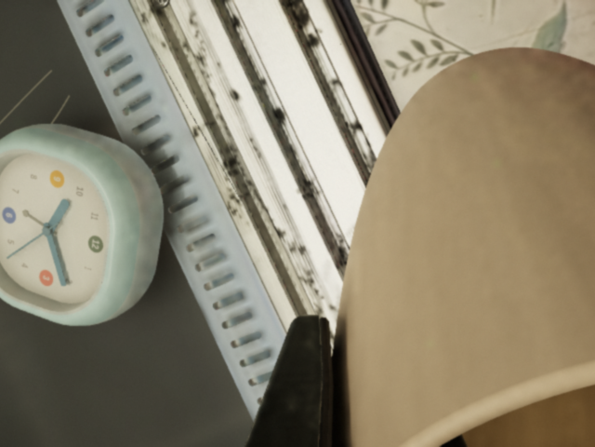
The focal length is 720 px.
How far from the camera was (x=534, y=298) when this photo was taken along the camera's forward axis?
67 millimetres

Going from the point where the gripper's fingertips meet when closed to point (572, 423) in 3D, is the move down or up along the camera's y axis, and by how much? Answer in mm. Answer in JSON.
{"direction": "down", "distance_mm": 21}

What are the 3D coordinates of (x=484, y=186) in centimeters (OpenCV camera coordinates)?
(2.3, -0.5, 8.9)

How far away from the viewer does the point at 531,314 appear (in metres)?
0.07

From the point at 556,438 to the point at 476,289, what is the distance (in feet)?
0.26

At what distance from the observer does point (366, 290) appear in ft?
0.31

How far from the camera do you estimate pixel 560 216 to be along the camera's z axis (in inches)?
3.02

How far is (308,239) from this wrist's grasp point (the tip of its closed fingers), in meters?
0.24

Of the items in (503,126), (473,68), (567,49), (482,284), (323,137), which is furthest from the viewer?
(323,137)

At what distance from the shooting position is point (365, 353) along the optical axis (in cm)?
8.3

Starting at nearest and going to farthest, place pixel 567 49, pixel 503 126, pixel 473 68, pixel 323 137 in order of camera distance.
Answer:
pixel 503 126 → pixel 473 68 → pixel 567 49 → pixel 323 137

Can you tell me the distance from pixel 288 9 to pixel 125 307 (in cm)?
16.5

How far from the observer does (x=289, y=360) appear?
0.09 m

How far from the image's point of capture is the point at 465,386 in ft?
0.21

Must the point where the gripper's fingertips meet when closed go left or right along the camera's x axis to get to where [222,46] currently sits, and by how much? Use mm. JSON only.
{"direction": "left", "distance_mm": 42}

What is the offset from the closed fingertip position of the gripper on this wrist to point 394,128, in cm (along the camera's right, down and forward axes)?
(1.2, -3.6, 3.5)

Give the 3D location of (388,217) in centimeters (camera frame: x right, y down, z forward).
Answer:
(1.3, -0.1, 10.3)

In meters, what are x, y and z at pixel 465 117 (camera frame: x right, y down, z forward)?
(0.026, -0.016, 0.110)

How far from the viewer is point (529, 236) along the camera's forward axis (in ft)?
0.25

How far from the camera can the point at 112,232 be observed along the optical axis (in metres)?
0.33

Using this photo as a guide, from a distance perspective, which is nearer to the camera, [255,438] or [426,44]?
[255,438]

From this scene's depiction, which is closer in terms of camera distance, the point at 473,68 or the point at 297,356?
the point at 297,356

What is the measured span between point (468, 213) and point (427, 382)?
2.5cm

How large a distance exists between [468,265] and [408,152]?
41mm

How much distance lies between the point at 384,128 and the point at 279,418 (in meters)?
0.26

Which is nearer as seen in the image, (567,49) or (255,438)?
(255,438)
